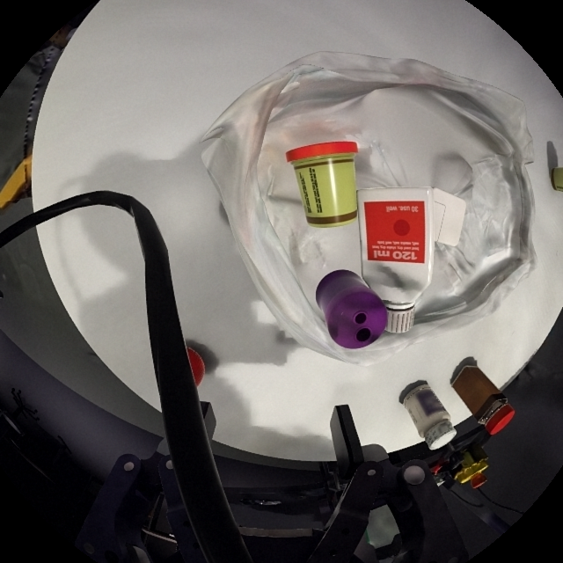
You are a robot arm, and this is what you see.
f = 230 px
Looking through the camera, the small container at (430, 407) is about 214 mm away.
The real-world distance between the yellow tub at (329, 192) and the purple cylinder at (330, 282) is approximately 75 mm.
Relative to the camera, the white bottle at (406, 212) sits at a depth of 134 mm.
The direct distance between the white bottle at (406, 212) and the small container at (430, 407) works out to 239 mm.
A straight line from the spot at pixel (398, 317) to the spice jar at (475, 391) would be 213 mm long.
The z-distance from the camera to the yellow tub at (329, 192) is 136 mm.
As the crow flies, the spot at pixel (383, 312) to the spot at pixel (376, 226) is 60 mm.
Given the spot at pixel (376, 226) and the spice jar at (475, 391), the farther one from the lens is the spice jar at (475, 391).
